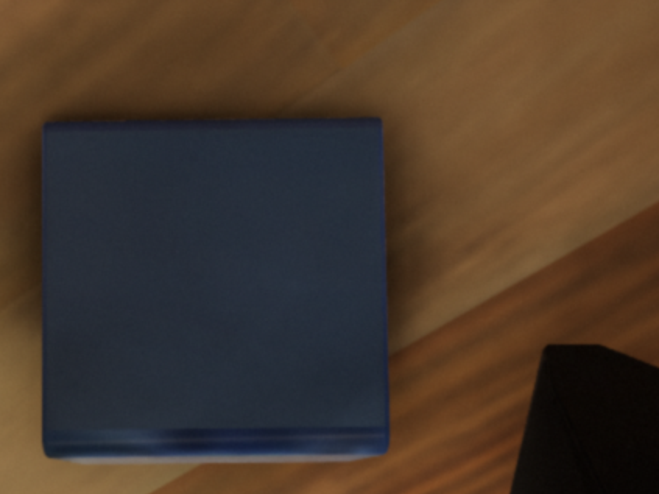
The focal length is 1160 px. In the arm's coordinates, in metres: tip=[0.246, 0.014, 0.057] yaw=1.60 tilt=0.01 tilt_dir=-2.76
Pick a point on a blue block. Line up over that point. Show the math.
Blue block: at (243, 321)
Going straight down, the gripper lands at: (217, 405)
Offset right in the picture ≈ 0.002 m
Offset up in the picture ≈ 0.005 m
Picture right, in the arm's axes = (cos(yaw), sin(yaw)) = (cos(1.60), sin(1.60)) = (-0.029, 1.000)
Picture up, in the arm's axes = (-sin(yaw), cos(yaw)) = (-1.000, -0.029)
Move = offset right × picture right + offset up × picture up = 0.002 × (-0.029, 1.000) + 0.005 × (-1.000, -0.029) = (-0.005, 0.002) m
Target = tip + move = (0.246, 0.014) + (-0.005, 0.002) = (0.241, 0.016) m
Length of the move = √((-0.005)² + 0.002²) = 0.005 m
Already lined up (within 0.02 m)? 0.005 < 0.02, so yes
